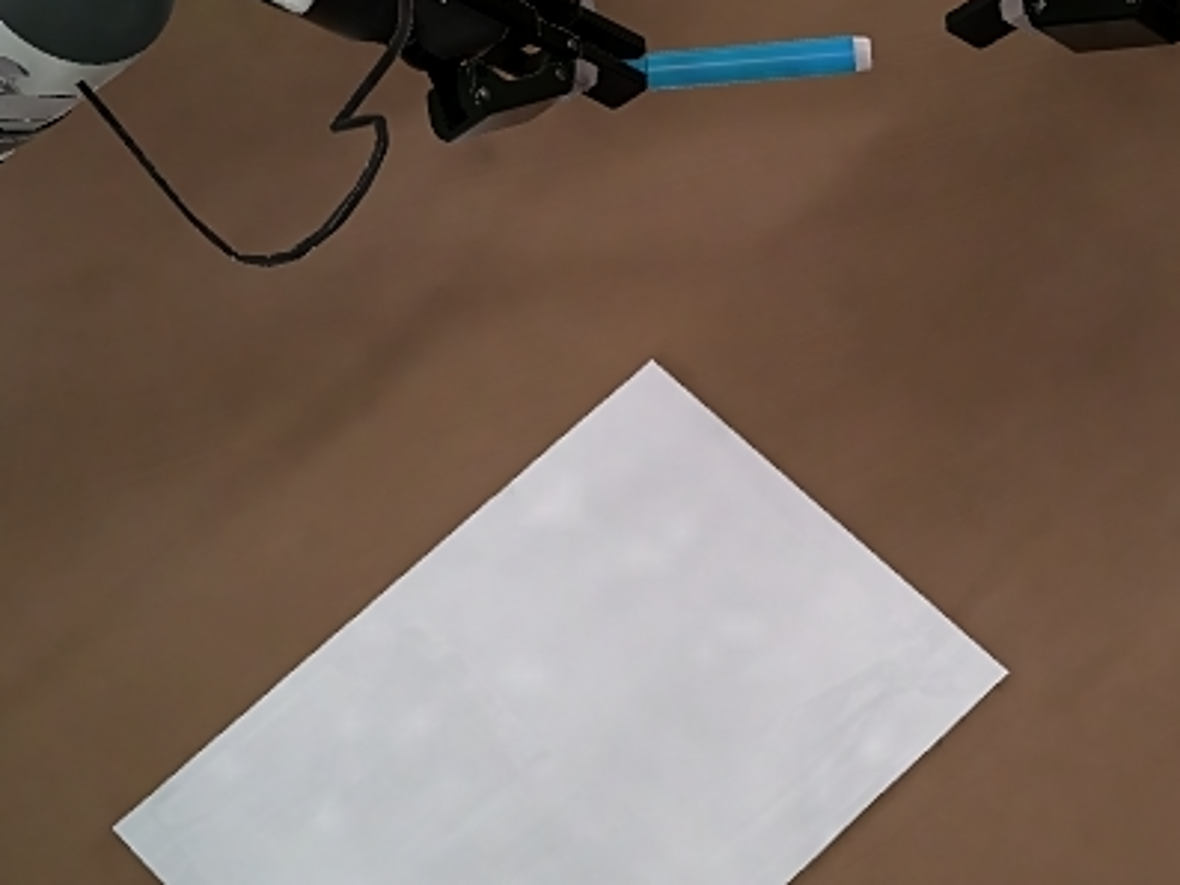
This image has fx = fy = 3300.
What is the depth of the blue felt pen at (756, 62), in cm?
135.8
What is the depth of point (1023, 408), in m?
1.387
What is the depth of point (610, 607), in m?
1.351
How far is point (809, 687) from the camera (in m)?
1.326
